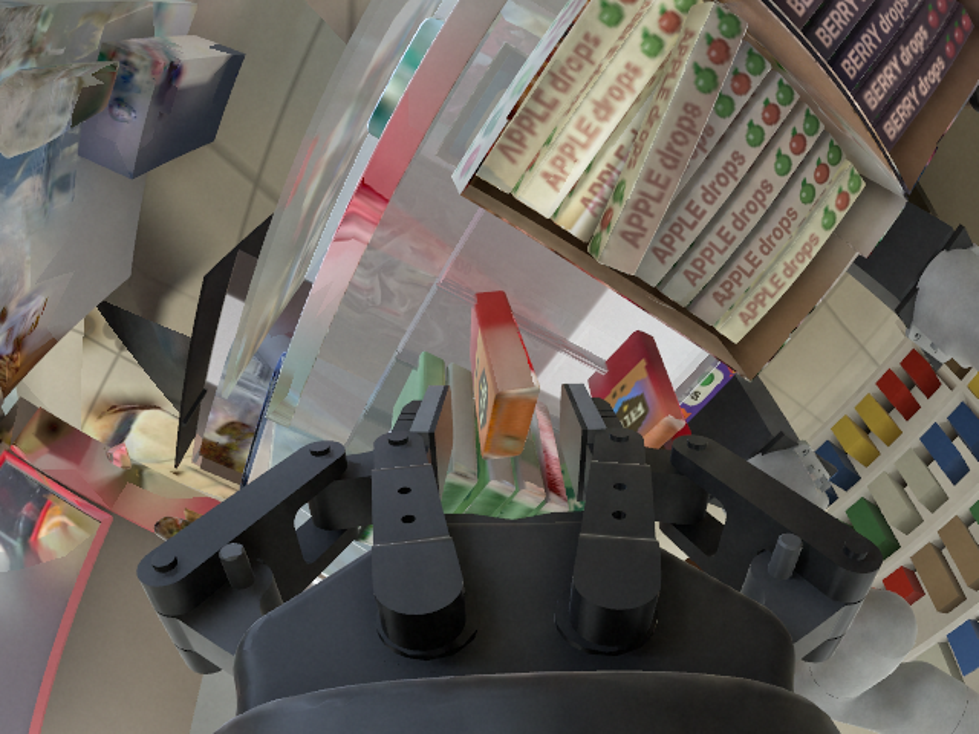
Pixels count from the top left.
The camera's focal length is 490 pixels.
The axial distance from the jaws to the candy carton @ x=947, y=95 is 0.02 meters.
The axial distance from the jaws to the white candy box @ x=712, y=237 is 0.05 meters.
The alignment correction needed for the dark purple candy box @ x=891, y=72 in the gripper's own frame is 0.17 meters right and 0.14 meters up.
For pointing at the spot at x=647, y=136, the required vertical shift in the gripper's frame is up.
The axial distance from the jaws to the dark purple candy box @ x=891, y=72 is 0.02 meters.
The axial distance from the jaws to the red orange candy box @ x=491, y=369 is 0.02 meters.
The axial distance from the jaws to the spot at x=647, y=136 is 0.03 meters.
